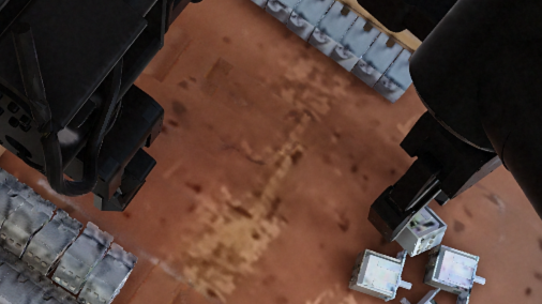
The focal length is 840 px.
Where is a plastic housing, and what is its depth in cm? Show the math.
Location: (385, 57)
Opposite edges: (361, 80), (387, 47)
Size in the image = sqrt((387 - 361)^2 + (80 - 47)^2) = 42 px
Physical size ≈ 3.7 cm
Depth = focal length * physical size / size in the image = 840 * 3.7 / 42 = 74.0 cm
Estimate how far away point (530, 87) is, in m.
0.38
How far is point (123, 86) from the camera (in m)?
0.43
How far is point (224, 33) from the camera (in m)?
0.72
